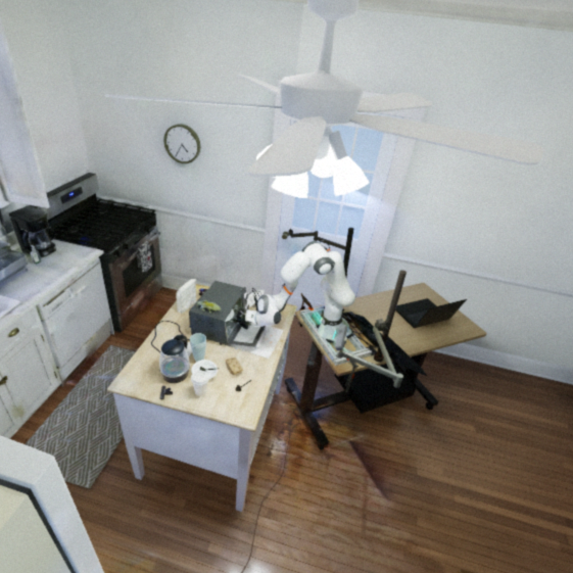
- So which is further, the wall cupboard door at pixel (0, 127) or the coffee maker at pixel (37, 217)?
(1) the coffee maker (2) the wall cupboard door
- (1)
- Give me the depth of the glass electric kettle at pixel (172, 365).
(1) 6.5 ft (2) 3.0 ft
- (1)
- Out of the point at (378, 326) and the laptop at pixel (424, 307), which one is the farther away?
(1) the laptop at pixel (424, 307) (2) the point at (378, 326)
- (1)
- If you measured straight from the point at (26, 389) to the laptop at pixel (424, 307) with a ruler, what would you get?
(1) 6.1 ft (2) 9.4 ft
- (2)
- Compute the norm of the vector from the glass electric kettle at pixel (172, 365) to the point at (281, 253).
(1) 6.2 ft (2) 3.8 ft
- (1)
